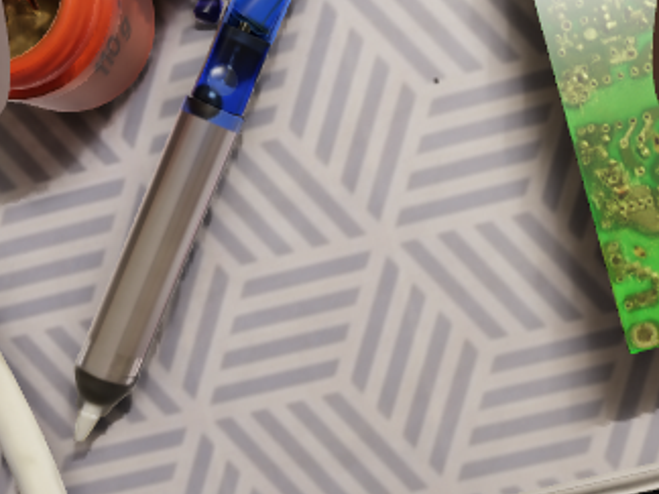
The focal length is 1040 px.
Prompt: i need the depth for pixel (515,51)
Response: 0.362 meters

Prompt: Determine whether pixel (25,196) is located at a distance greater than 0.2 meters from the camera. True or false?
Response: true

Prompt: What is the depth value of pixel (397,110)?
Response: 0.369 meters

